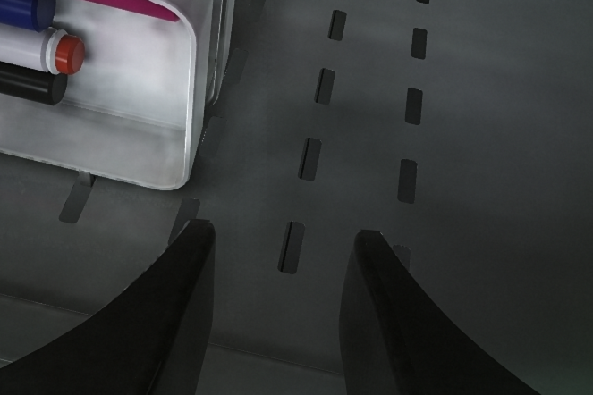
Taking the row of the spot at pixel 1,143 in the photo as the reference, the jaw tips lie below it.
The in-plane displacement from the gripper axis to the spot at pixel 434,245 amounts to 0.055 m to the right and 0.050 m down.
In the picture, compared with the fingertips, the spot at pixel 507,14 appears higher.
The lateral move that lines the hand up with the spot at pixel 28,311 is 0.077 m to the left.
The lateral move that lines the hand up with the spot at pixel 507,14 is 0.108 m to the right.
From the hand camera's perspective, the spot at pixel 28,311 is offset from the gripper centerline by 0.045 m down.
